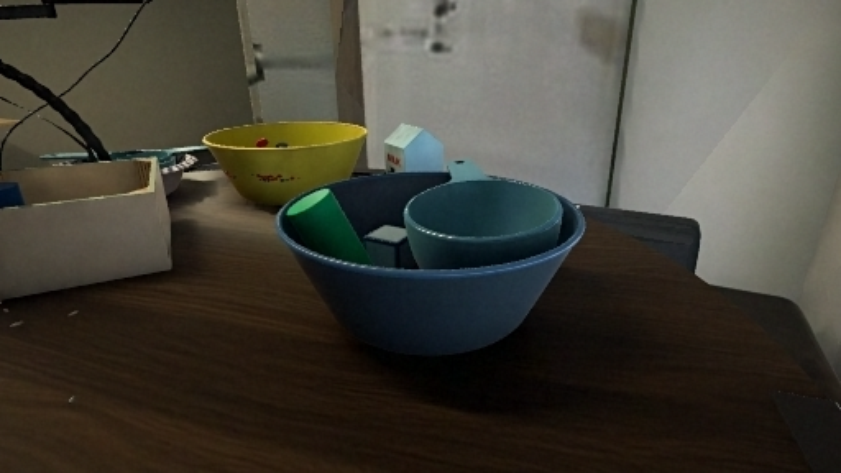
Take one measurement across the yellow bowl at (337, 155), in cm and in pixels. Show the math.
Actual size ≈ 14.0 cm
Edge pixels: (218, 163), (356, 163)
Apparent size = 356 - 218 = 138 px
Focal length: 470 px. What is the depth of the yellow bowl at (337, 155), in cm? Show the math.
Depth = focal length · actual size / apparent size = 470 · 14.0 / 138 = 47.7 cm
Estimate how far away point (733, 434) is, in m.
0.203
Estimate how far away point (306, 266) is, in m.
0.235
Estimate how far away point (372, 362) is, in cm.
25.1
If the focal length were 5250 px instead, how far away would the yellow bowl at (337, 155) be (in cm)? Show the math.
Depth = focal length · actual size / apparent size = 5250 · 14.0 / 138 = 532.6 cm
